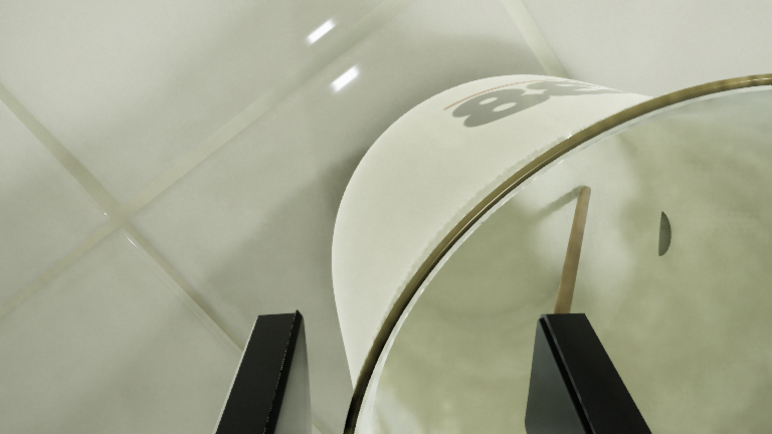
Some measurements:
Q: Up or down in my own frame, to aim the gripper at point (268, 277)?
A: down
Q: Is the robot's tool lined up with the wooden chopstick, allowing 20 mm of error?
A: no
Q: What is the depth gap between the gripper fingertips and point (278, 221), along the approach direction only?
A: 71 mm
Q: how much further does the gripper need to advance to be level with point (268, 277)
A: 69 mm
